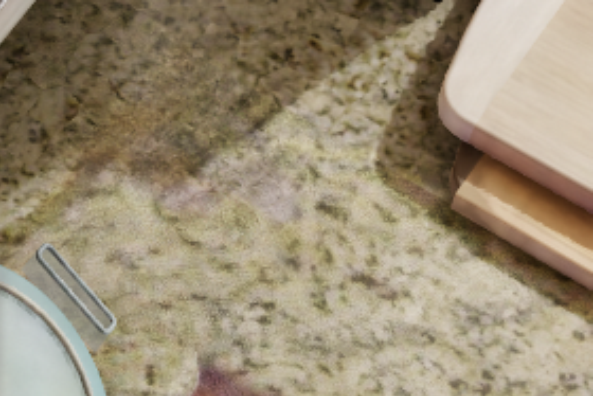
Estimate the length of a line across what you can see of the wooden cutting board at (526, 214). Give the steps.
Real span ~ 3.6 cm
Edges: (510, 243), (543, 186)
Apparent span = sqrt((543 - 510)**2 + (243 - 186)**2) = 66 px
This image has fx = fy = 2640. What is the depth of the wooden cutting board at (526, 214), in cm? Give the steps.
Distance from the camera = focal length * real span / apparent span = 2640 * 3.6 / 66 = 144.0 cm
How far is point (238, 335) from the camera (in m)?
1.39
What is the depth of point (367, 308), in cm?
140.5
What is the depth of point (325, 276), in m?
1.41
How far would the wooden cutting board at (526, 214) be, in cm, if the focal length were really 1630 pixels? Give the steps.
Distance from the camera = focal length * real span / apparent span = 1630 * 3.6 / 66 = 88.9 cm
